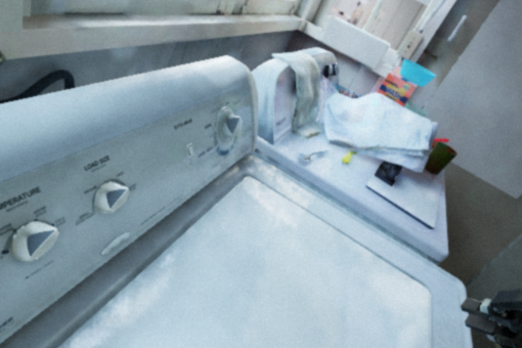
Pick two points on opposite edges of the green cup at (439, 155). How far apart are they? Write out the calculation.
Actual size ≈ 11.6 cm
Edges: (427, 170), (448, 146)
Size in pixels = √((448 − 427)² + (170 − 146)²) = 32 px
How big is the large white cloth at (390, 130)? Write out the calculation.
Actual size ≈ 34.3 cm
Edges: (324, 109), (432, 143)
Size in pixels = √((432 − 324)² + (143 − 109)²) = 113 px
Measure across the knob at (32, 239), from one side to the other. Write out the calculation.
Actual size ≈ 3.3 cm
Edges: (20, 227), (45, 252)
Size in pixels = √((45 − 20)² + (252 − 227)²) = 35 px
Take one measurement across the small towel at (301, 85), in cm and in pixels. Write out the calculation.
Actual size ≈ 25.5 cm
Edges: (292, 52), (315, 136)
Size in pixels = √((315 − 292)² + (136 − 52)²) = 87 px
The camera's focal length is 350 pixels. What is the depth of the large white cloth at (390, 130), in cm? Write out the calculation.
Distance = focal length × actual size ÷ size in pixels = 350 × 34.3 ÷ 113 = 106.2 cm
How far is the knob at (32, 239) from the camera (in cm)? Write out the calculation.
Distance = focal length × actual size ÷ size in pixels = 350 × 3.3 ÷ 35 = 33.0 cm
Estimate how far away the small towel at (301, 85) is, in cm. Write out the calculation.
Distance = focal length × actual size ÷ size in pixels = 350 × 25.5 ÷ 87 = 102.6 cm
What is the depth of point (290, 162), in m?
0.87
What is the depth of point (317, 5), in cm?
153.4
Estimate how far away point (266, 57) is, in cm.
148.3
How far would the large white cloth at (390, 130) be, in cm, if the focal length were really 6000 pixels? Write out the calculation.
Distance = focal length × actual size ÷ size in pixels = 6000 × 34.3 ÷ 113 = 1821.2 cm
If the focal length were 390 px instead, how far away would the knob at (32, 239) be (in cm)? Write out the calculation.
Distance = focal length × actual size ÷ size in pixels = 390 × 3.3 ÷ 35 = 36.8 cm
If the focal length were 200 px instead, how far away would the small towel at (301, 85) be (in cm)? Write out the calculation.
Distance = focal length × actual size ÷ size in pixels = 200 × 25.5 ÷ 87 = 58.6 cm
